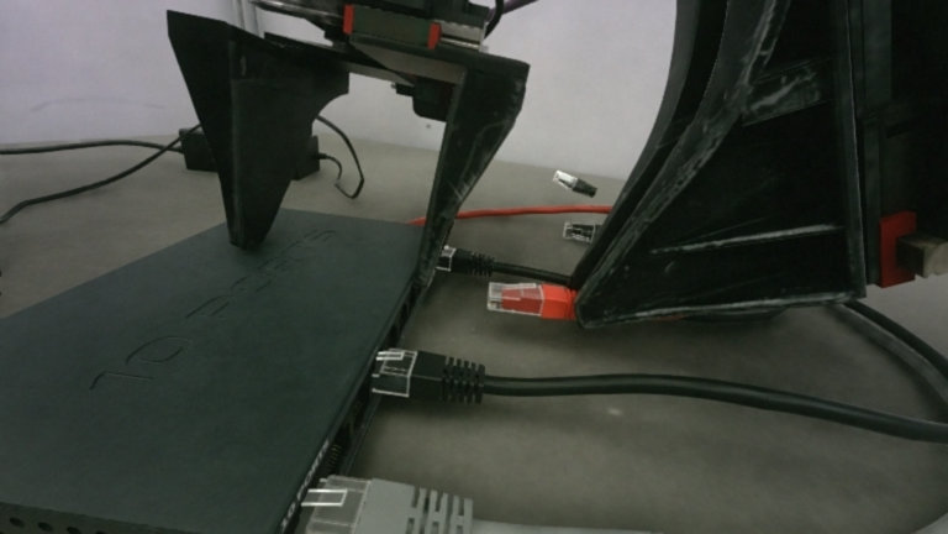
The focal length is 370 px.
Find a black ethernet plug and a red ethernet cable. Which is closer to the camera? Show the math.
Black ethernet plug: at (574, 187), depth: about 36.0 cm
Red ethernet cable: at (514, 210), depth: about 31.5 cm
Depths: 31.5 < 36.0
Closer to the camera: red ethernet cable
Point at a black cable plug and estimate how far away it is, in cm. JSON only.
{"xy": [459, 258], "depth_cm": 18.7}
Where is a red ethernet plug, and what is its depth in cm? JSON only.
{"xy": [561, 300], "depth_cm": 14.4}
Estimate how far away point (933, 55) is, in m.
0.088
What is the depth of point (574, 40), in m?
0.524
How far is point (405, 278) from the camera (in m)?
0.144
